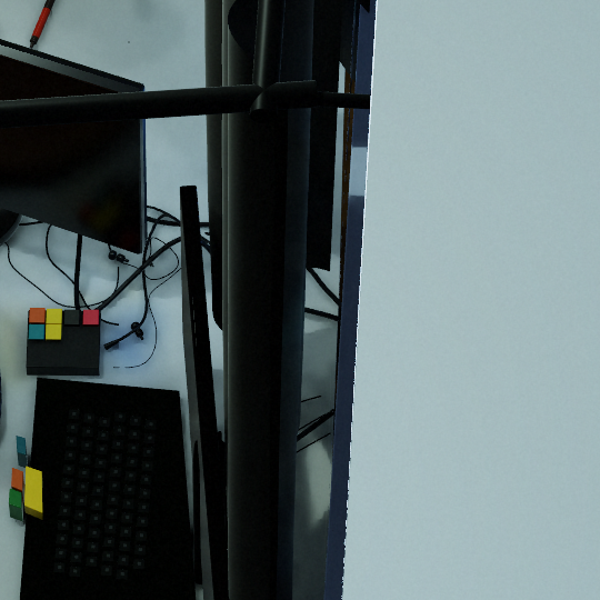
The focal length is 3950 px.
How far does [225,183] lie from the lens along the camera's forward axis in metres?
3.862

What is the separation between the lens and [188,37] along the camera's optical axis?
5.004 metres

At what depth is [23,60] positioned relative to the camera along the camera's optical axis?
14.661 ft

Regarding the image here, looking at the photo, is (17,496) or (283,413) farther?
(17,496)

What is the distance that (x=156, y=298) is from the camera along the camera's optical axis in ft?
15.797

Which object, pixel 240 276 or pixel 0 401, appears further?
pixel 0 401

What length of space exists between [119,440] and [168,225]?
314 millimetres

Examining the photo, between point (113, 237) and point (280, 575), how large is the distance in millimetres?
611

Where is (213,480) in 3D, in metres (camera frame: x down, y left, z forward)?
(0.193, 0.092, 4.227)

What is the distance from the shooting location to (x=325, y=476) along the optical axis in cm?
469.8

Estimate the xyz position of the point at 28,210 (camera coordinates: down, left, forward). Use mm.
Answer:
(-107, 326, 4737)

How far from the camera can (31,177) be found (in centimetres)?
466.9

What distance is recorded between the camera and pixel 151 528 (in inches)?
182.65

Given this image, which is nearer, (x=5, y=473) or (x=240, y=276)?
(x=240, y=276)

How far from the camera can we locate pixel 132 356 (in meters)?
4.775

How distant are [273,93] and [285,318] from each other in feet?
2.071

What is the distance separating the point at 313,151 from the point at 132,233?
1.074ft
